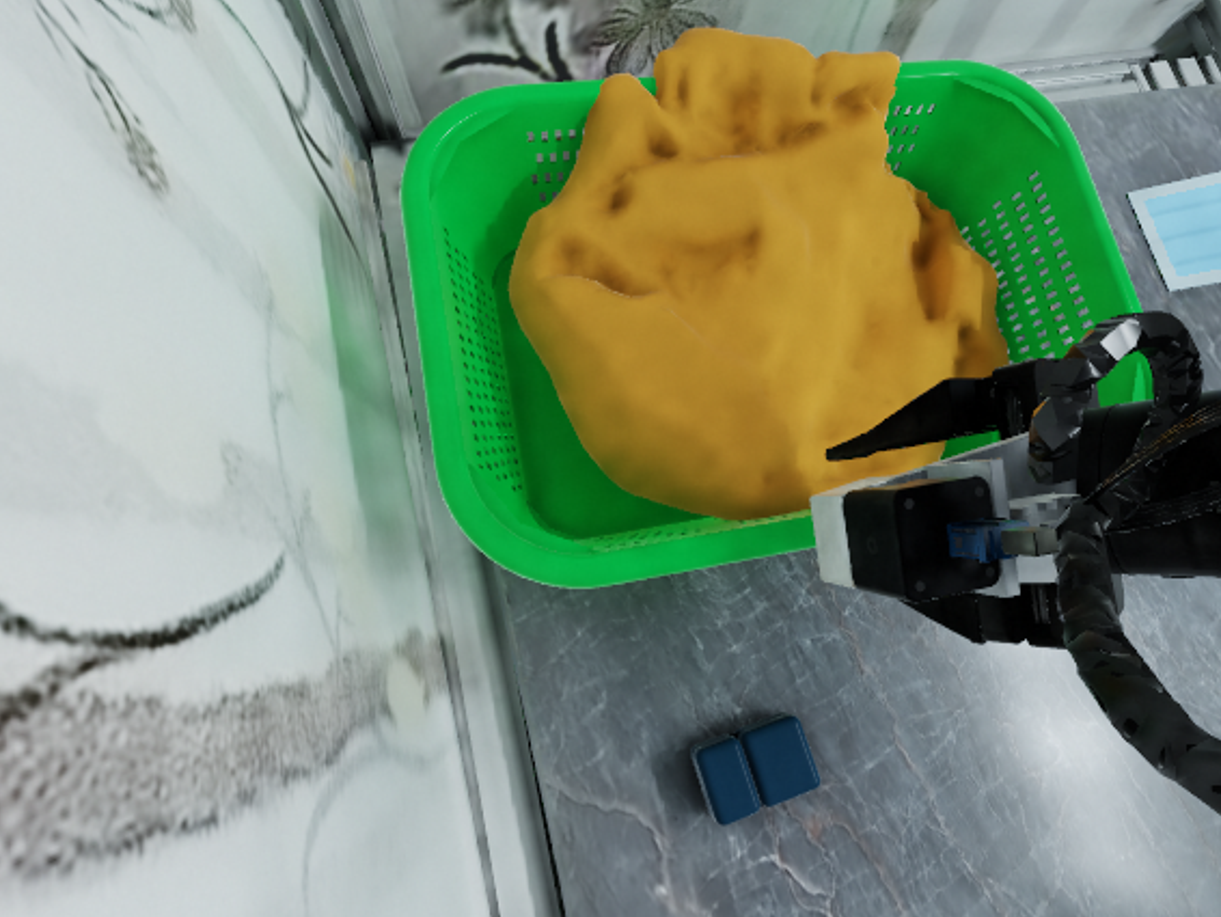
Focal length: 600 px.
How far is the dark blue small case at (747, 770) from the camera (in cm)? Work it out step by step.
Actual size ≈ 6.4 cm
Endpoints: (701, 788), (808, 748)
Size in pixels = √((808 - 701)² + (788 - 748)²) = 114 px
Distance from the camera = focal length × actual size / size in pixels = 600 × 6.4 / 114 = 33.7 cm
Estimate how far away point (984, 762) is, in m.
0.366
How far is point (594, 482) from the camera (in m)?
0.374
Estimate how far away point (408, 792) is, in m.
0.271
